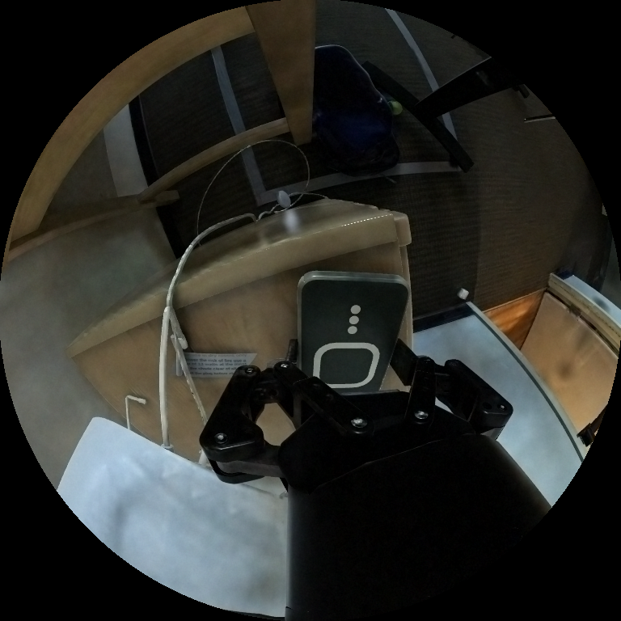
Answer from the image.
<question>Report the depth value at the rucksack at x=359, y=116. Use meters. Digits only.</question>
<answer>0.511</answer>
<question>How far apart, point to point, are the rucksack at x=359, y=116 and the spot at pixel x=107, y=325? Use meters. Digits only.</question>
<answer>0.867</answer>
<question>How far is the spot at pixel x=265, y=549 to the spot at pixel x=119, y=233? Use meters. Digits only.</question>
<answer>0.824</answer>
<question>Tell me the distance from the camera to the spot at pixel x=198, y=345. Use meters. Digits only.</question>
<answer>0.183</answer>
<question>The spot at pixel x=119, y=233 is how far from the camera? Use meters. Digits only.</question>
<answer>0.469</answer>
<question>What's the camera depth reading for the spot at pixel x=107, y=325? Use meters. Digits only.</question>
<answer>0.169</answer>
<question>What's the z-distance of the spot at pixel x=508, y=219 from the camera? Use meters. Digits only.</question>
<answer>0.723</answer>
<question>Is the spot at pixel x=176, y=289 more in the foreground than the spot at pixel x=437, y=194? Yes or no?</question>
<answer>yes</answer>
